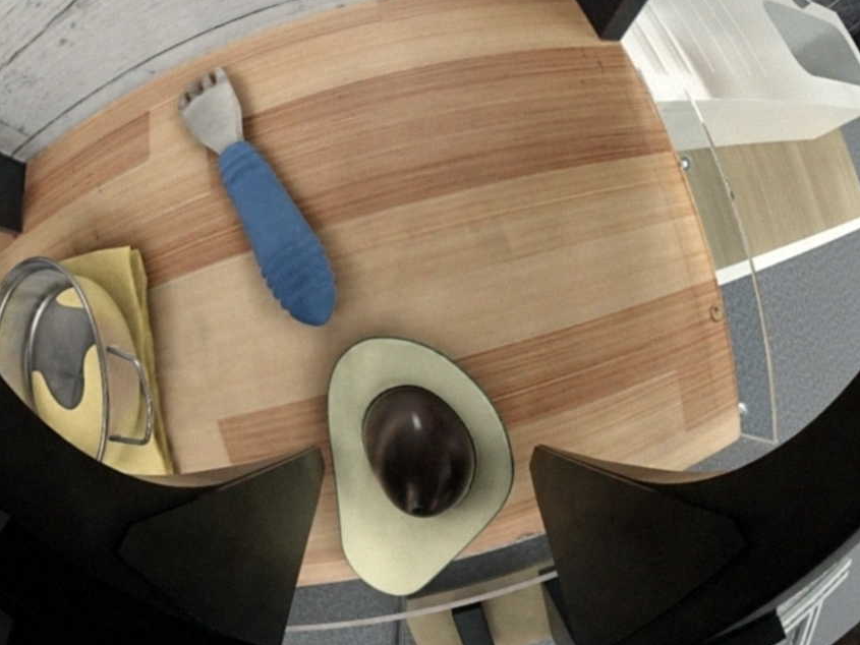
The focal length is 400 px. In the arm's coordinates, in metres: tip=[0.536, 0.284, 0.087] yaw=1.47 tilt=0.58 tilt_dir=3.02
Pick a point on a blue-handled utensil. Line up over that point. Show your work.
Blue-handled utensil: pixel (254, 192)
Where the gripper would land: (426, 443)
Offset right in the picture ≈ -0.064 m
Offset up in the picture ≈ 0.092 m
Picture right, in the arm's axes = (cos(yaw), sin(yaw)) = (cos(1.47), sin(1.47)) = (0.101, 0.995)
Picture up, in the arm's axes = (-sin(yaw), cos(yaw)) = (-0.995, 0.101)
Move = offset right * picture right + offset up * picture up = -0.064 * (0.101, 0.995) + 0.092 * (-0.995, 0.101) = (-0.098, -0.054) m
Target = tip + move = (0.536, 0.284) + (-0.098, -0.054) = (0.438, 0.230) m
Length of the move = sqrt((-0.098)^2 + (-0.054)^2) = 0.112 m
Lined up already (within 0.02 m)? 0.112 >= 0.02, so no
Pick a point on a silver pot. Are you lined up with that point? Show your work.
Silver pot: pixel (48, 348)
Where the gripper would land: (426, 443)
Offset right in the picture ≈ -0.183 m
Offset up in the picture ≈ 0.031 m
Picture right, in the arm's axes = (cos(yaw), sin(yaw)) = (cos(1.47), sin(1.47)) = (0.101, 0.995)
Picture up, in the arm's axes = (-sin(yaw), cos(yaw)) = (-0.995, 0.101)
Move = offset right * picture right + offset up * picture up = -0.183 * (0.101, 0.995) + 0.031 * (-0.995, 0.101) = (-0.049, -0.179) m
Target = tip + move = (0.536, 0.284) + (-0.049, -0.179) = (0.487, 0.105) m
Length of the move = sqrt((-0.049)^2 + (-0.179)^2) = 0.186 m
Lined up (within 0.02 m)? 0.186 >= 0.02, so no
